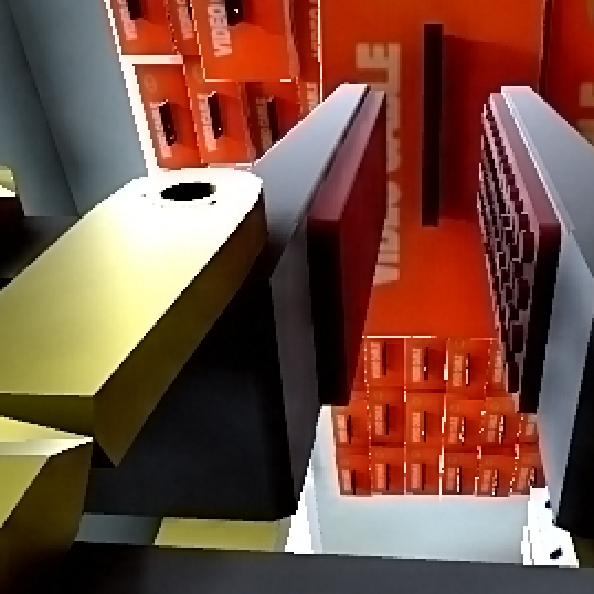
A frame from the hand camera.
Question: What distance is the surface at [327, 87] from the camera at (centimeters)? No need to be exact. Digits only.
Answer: 12

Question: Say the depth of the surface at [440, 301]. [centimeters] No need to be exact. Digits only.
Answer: 13

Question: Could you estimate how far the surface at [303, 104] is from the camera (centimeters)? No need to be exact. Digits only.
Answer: 54

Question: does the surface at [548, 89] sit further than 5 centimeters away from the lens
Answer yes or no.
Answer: yes

